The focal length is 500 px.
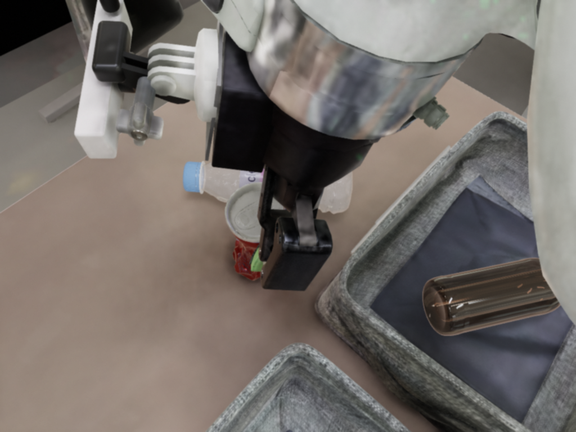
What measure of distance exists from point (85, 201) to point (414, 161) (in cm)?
36.3

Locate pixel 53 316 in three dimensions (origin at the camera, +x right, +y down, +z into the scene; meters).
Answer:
(-0.208, 0.090, 0.442)

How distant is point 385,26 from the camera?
0.505 feet

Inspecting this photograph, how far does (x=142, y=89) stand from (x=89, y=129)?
0.028 m

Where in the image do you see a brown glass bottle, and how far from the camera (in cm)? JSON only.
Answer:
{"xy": [512, 282], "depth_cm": 43.1}

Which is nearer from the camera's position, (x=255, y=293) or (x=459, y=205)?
(x=255, y=293)

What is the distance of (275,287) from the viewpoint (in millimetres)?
293

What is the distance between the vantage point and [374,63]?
16.5cm

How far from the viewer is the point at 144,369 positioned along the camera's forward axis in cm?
42.2

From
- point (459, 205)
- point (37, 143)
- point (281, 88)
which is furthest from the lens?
point (37, 143)

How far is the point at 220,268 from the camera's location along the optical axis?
480 mm

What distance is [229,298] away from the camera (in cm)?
46.3

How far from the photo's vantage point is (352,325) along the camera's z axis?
0.410m

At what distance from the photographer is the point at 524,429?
1.104 feet

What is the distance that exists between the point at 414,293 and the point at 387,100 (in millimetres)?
327

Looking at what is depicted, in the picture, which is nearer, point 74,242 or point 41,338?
point 41,338

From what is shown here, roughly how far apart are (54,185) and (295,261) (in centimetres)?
36.2

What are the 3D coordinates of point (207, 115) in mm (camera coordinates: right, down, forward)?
(-36, -45, 224)
